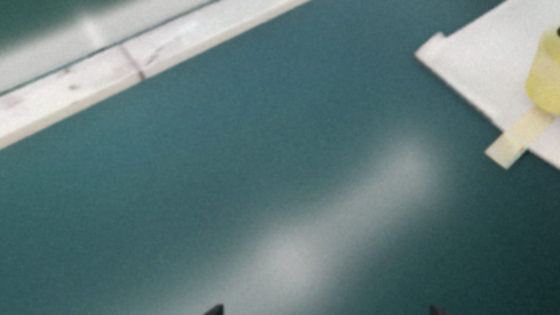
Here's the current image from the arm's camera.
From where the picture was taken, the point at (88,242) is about thirty-two centimetres away.
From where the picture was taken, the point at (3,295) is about thirty centimetres away.
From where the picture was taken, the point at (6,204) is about thirty-four centimetres away.
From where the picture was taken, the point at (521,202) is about thirty-one centimetres away.
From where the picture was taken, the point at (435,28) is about forty-one centimetres away.
